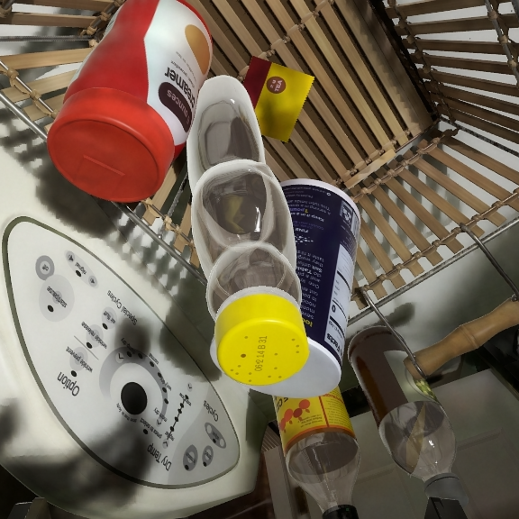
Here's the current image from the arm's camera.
Q1. Up or down relative to the camera picture to get the arm pointing at the jar near (139,40)? Format: JSON
A1. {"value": "up"}

Q2. For alignment with the jar near (139,40), is a left correction of the hand required? Format: JSON
A2. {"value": true}

Q3. What left-right and up-down translation of the end effector aligns it with the yellow sachet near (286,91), leaving depth alone? Use centimeters. Format: JSON Use signs: + is left and down.
A3. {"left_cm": -4.1, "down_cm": -7.2}

Q4. How far do I shift left or right to line up with the bottle near (314,467)? Use centimeters. Format: JSON Positive means left.
A4. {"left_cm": -7.0}

Q5. What's the gripper-frame vertical offset between the gripper's line and the slatted basket near (344,109)? Use centimeters. Format: JSON Use signs: + is down.
A5. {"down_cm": -5.8}

Q6. Give me the side offset to the spot at (318,111), measured from the fingertips. Use centimeters. Format: JSON Count left as positive.
A6. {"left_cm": -6.7}

Q7. what's the forward distance to the slatted basket near (344,109) from the fingertips along the approach axis
Use centimeters. Format: JSON
A7. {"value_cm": 30.7}

